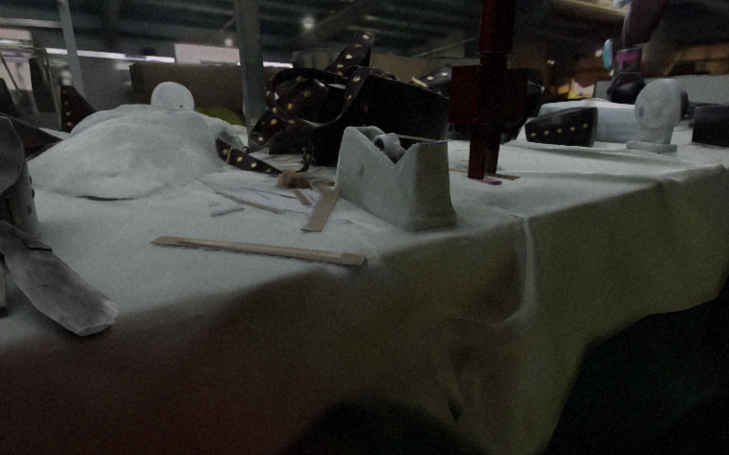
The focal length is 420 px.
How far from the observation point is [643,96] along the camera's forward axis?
3.910ft

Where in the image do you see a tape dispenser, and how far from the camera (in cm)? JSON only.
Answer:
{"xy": [421, 186], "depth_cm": 46.3}

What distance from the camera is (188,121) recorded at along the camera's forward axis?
86.4cm

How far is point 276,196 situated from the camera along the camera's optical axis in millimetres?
620

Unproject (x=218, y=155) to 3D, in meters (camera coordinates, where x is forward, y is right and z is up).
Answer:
(0.857, -0.299, 0.147)

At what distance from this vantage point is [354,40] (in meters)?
0.957

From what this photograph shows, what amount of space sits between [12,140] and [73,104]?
126.4cm

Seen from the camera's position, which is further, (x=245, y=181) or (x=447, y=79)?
(x=447, y=79)

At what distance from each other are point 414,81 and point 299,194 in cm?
45.9

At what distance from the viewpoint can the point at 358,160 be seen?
1.871 feet

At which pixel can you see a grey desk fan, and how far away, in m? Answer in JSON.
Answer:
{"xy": [667, 98], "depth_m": 1.127}

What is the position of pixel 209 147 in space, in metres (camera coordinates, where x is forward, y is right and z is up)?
(0.867, -0.321, 0.166)

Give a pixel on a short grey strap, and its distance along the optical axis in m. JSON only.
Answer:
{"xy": [54, 282], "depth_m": 0.295}

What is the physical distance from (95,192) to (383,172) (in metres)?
0.425

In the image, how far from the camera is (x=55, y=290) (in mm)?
287

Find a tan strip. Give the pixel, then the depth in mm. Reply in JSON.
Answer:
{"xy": [180, 241], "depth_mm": 423}

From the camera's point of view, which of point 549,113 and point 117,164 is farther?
point 549,113

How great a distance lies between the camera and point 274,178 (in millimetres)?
762

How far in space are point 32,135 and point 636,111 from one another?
60.25 inches

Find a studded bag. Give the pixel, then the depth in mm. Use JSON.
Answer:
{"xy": [261, 132], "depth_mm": 795}

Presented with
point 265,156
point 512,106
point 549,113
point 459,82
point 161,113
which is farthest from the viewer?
point 549,113

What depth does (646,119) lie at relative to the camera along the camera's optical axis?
118.8cm
